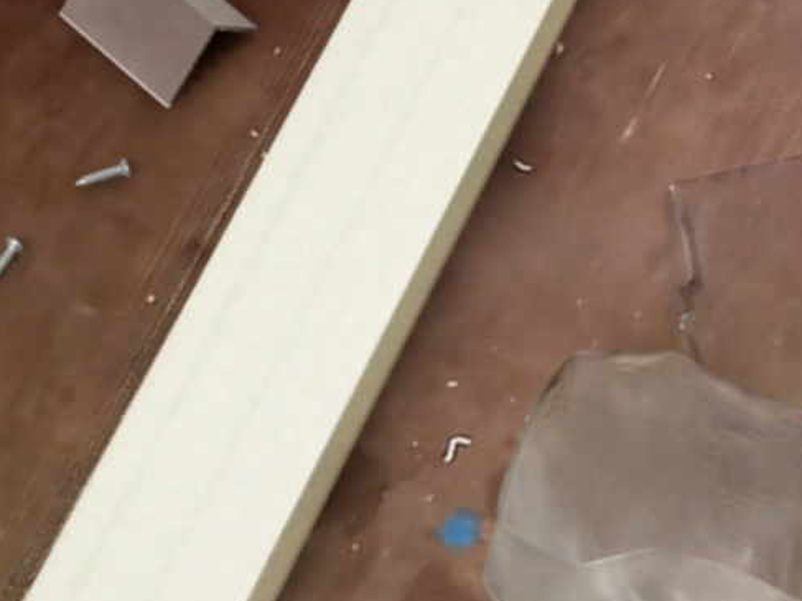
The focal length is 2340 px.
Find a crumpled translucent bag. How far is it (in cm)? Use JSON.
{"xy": [741, 583], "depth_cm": 64.6}
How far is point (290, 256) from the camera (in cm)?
77.3
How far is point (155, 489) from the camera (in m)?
0.742
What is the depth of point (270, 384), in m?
0.756
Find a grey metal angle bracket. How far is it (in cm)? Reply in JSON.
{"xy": [111, 0], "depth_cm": 84.6}
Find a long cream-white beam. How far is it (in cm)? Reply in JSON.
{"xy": [269, 460], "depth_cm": 74.5}
